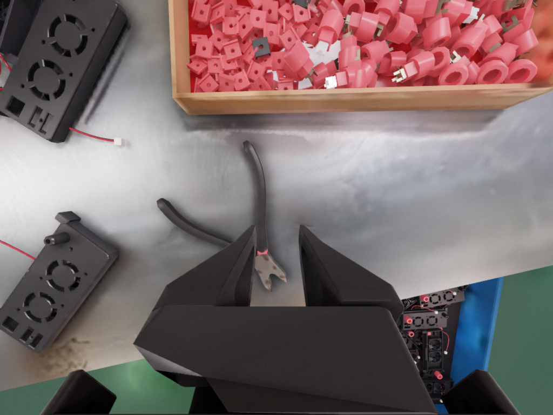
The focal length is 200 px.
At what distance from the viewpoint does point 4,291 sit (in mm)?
214

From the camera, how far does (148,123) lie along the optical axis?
19.4 cm

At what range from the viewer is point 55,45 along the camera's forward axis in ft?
0.585

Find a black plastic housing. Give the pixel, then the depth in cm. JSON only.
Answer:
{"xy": [48, 285], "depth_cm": 19.7}

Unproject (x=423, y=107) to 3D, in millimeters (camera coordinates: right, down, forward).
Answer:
(137, -93, 185)

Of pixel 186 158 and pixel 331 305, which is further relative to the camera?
pixel 186 158

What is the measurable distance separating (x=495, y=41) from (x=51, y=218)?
1.425 ft

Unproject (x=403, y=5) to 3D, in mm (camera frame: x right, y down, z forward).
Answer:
(108, -171, 168)

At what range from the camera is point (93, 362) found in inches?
8.78

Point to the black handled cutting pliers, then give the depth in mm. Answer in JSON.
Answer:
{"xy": [262, 268], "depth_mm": 200}

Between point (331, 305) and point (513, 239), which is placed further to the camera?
point (513, 239)

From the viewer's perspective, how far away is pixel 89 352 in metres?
0.222

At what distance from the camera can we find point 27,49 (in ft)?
0.567

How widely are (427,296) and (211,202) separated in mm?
706

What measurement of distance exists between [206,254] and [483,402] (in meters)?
0.203

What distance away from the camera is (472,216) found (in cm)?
20.3

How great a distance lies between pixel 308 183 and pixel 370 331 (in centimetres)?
15.8

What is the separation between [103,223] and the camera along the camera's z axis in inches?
8.08

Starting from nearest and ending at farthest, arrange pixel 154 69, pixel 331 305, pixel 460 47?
pixel 331 305 < pixel 460 47 < pixel 154 69
